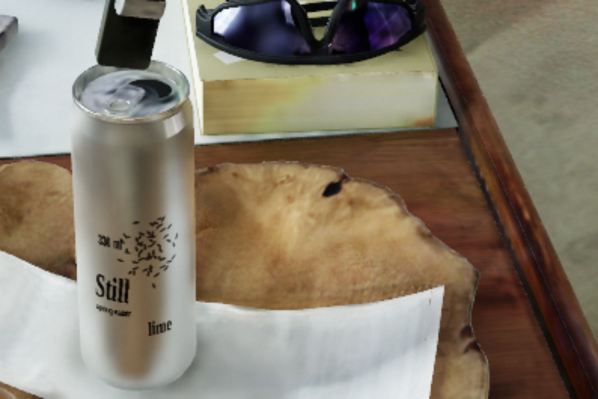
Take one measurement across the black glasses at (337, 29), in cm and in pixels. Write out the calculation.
Real size ~ 13.3 cm
Opposite edges: (195, 22), (421, 34)
Size in the image = sqrt((421 - 195)**2 + (34 - 22)**2) = 226 px
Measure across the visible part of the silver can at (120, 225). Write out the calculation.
Real size ~ 5.5 cm
Opposite edges: (75, 226), (195, 225)
Size in the image = sqrt((195 - 75)**2 + (226 - 225)**2) = 120 px
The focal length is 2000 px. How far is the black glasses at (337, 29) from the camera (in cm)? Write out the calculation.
Depth = focal length * real size / size in the image = 2000 * 13.3 / 226 = 117.7 cm
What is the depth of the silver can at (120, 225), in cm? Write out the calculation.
Depth = focal length * real size / size in the image = 2000 * 5.5 / 120 = 91.7 cm
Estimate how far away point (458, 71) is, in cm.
119.1
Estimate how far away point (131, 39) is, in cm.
78.4
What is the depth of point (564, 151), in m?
1.866
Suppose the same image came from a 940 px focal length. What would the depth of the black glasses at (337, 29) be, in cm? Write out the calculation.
Depth = focal length * real size / size in the image = 940 * 13.3 / 226 = 55.3 cm
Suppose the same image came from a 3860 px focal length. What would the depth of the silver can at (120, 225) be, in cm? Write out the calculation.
Depth = focal length * real size / size in the image = 3860 * 5.5 / 120 = 176.9 cm
